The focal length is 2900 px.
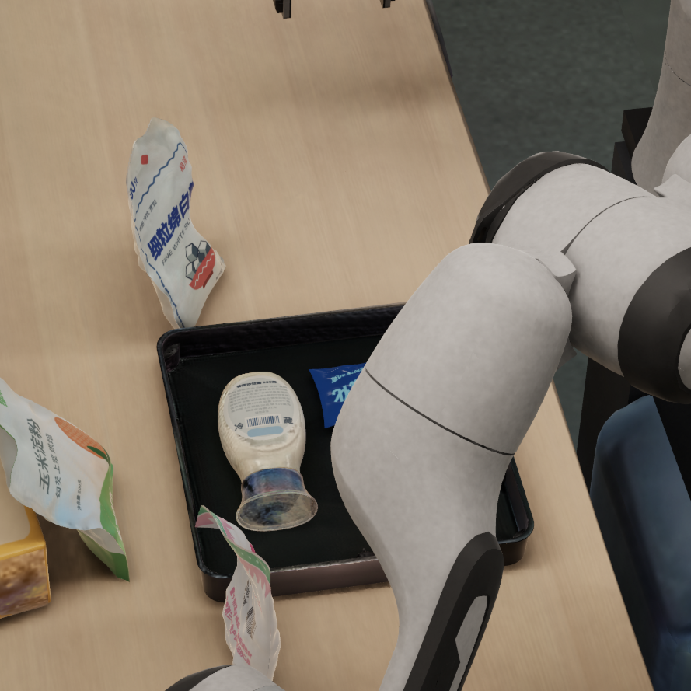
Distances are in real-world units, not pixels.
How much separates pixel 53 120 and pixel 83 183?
91 mm

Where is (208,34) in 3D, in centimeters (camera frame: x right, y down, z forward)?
(-13.2, -30.1, 280.2)

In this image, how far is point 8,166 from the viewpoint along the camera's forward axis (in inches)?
105.10

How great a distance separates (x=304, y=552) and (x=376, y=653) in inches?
4.48

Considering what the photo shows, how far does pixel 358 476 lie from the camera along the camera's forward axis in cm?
179.9

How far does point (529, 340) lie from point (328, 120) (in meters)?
0.97

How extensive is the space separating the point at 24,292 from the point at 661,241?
0.89m

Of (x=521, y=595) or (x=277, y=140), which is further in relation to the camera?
(x=277, y=140)

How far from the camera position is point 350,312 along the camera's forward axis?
2.50 meters

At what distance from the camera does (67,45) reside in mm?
2787

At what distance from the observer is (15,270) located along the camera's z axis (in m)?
2.58

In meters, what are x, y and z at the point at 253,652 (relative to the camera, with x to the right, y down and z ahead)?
(-0.070, 0.236, 2.222)

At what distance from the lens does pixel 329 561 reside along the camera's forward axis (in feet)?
7.58

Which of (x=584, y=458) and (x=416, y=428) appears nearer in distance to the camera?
(x=416, y=428)

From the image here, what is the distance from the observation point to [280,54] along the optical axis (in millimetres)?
2785

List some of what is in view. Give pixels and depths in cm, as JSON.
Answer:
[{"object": "squeeze bottle", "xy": [260, 426], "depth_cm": 239.3}, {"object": "white sugar bag", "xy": [165, 161], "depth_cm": 246.8}]

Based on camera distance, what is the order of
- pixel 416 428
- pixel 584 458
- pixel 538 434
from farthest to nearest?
pixel 584 458 > pixel 538 434 > pixel 416 428

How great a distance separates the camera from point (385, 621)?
2.32m
